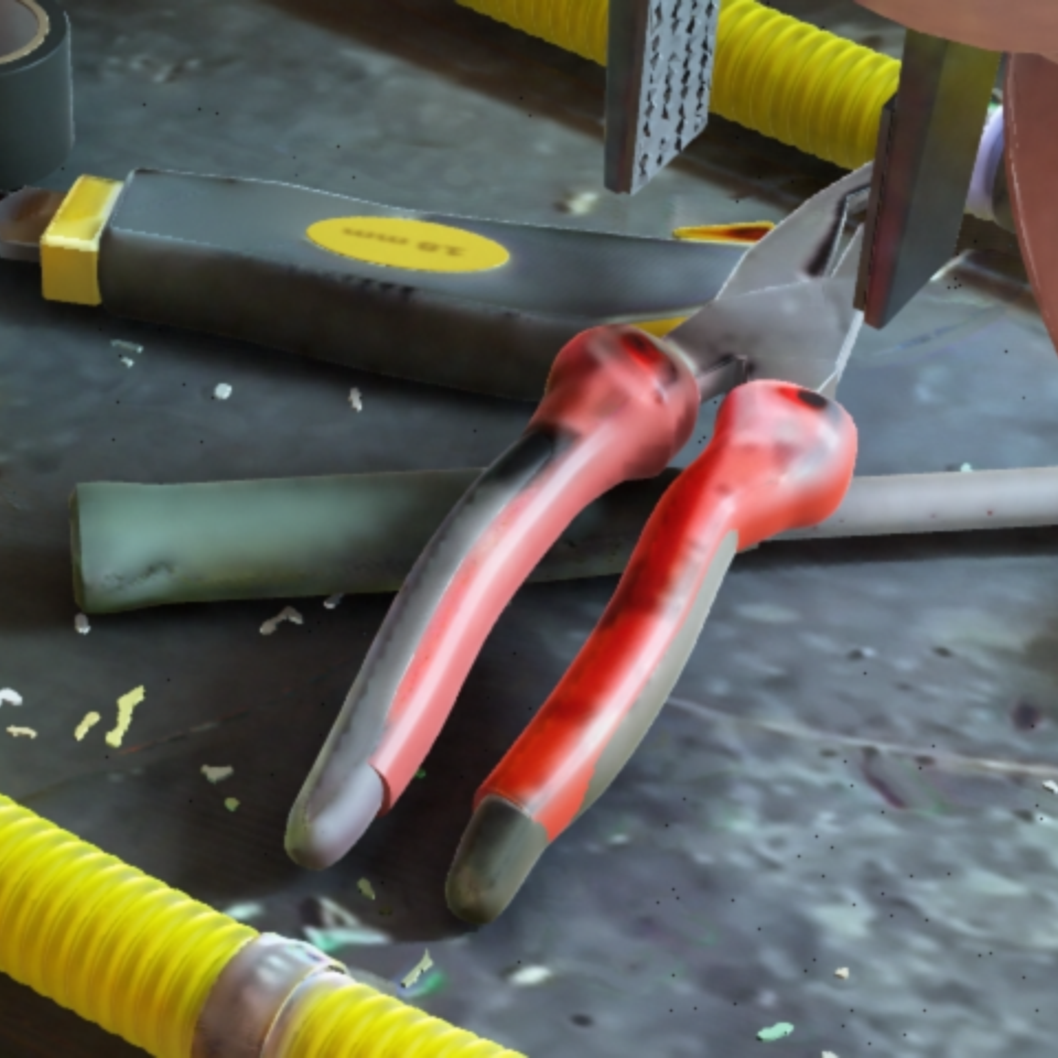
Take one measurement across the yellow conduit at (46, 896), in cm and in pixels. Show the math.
Physical span ~ 2.4 cm
Edges: (6, 971), (79, 839)
Apparent span = sqrt((79 - 6)**2 + (971 - 839)**2) = 151 px
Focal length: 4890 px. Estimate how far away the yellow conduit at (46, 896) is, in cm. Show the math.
Depth = focal length * physical span / apparent span = 4890 * 2.4 / 151 = 77.7 cm
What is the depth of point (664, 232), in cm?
99.0
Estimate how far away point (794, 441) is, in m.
0.866
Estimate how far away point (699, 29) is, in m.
0.876
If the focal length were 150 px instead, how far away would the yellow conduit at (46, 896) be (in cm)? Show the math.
Depth = focal length * physical span / apparent span = 150 * 2.4 / 151 = 2.4 cm
